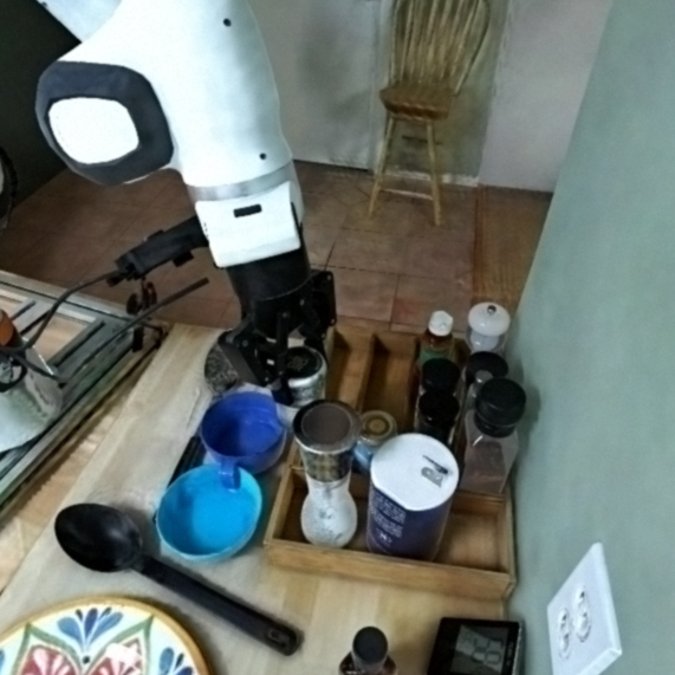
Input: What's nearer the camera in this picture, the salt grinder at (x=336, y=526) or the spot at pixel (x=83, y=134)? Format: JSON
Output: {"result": "spot at pixel (x=83, y=134)"}
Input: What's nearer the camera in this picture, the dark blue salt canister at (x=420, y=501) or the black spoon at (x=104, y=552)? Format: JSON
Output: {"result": "dark blue salt canister"}
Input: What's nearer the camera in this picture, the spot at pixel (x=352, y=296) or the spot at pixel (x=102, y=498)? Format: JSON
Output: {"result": "spot at pixel (x=102, y=498)"}
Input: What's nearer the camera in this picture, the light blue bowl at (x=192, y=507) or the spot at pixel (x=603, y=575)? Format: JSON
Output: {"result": "spot at pixel (x=603, y=575)"}
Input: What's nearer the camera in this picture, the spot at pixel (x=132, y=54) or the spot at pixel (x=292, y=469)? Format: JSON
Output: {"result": "spot at pixel (x=132, y=54)"}
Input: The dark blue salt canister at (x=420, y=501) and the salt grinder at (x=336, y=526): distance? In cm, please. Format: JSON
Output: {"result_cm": 12.6}
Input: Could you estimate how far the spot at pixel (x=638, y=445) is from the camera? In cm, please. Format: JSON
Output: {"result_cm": 30.2}
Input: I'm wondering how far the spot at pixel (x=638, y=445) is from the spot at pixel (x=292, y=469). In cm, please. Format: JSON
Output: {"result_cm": 40.6}
